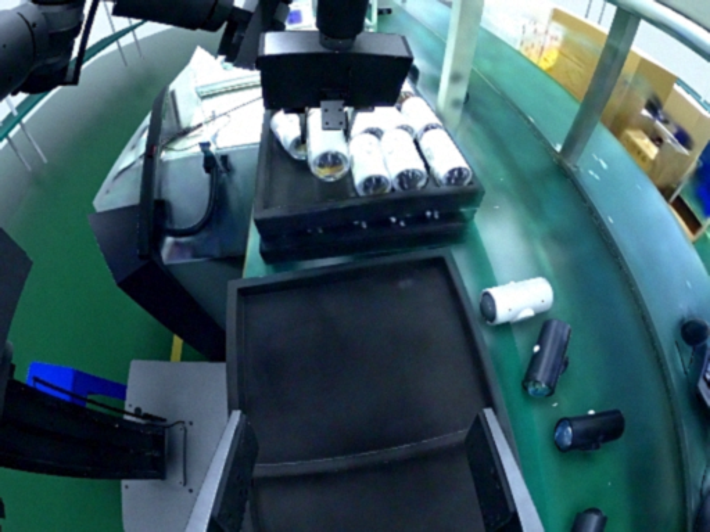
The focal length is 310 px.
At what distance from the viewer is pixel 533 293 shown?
0.394m

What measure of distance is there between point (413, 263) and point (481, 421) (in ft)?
1.180

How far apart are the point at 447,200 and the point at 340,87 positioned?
218mm

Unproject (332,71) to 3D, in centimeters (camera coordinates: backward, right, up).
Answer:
(-27.8, -2.3, 20.0)

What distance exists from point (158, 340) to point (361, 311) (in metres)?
1.142

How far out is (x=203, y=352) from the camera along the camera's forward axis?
28.65 inches

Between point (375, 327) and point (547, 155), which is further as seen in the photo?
point (547, 155)

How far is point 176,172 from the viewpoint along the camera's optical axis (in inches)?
25.88

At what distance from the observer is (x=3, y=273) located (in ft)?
0.391

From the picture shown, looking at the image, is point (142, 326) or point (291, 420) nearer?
point (291, 420)

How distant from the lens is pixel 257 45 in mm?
326

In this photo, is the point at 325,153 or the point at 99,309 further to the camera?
the point at 99,309

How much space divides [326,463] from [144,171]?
0.638m

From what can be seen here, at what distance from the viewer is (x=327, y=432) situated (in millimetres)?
343

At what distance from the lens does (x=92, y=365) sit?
105.5cm

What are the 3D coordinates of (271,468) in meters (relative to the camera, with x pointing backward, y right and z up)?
(-0.295, -0.095, -0.230)

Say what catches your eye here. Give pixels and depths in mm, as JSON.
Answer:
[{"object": "pale metal post", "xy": [472, 20], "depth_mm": 368}, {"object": "black cylinder", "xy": [574, 435], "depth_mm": 284}, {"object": "white cylinder", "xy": [402, 168], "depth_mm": 406}]

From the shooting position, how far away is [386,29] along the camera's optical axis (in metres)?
1.256
